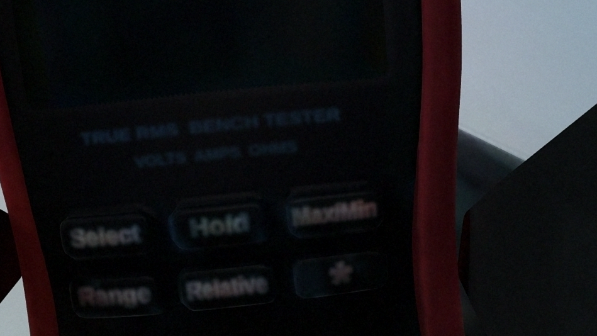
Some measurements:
**What depth does the camera see point column 472, row 278 at?
[1] 349 millimetres
[2] 88 millimetres
[3] 175 millimetres**
[2]

**i need the depth for point column 345, row 172
[1] 338 millimetres
[2] 172 millimetres
[3] 664 millimetres
[4] 87 millimetres**
[4]

**Depth reading at point column 50, row 129?
[1] 87 millimetres
[2] 40 millimetres**
[1]

**How far off is point column 413, row 125 from whoever took this picture?
[1] 154 millimetres
[2] 87 millimetres**
[2]

